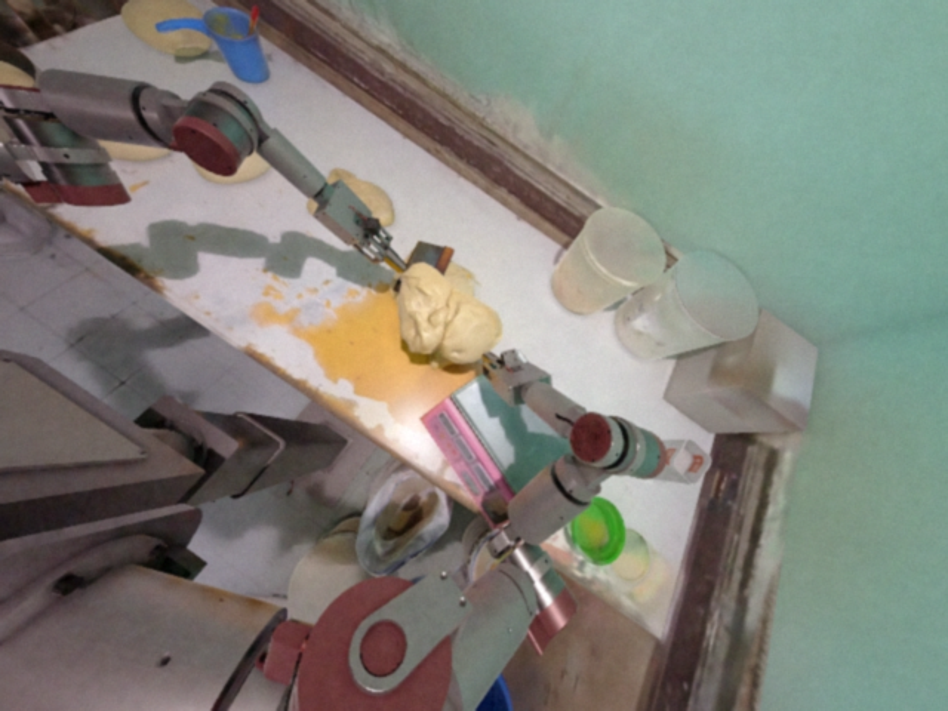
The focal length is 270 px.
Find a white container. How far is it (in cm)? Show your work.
Position in the image: (664, 323)
Endpoints: (673, 265), (694, 349)
Apparent size = sqrt((694 - 673)^2 + (349 - 265)^2) = 87 px
Real size ≈ 24.6 cm
Depth = focal length * real size / apparent size = 270 * 24.6 / 87 = 76.3 cm
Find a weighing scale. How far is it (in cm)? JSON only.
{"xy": [456, 452], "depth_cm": 69.7}
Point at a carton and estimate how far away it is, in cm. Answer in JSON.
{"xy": [768, 365], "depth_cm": 74.6}
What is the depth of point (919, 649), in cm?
42.9
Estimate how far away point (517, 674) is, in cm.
102.4
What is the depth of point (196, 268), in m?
0.740
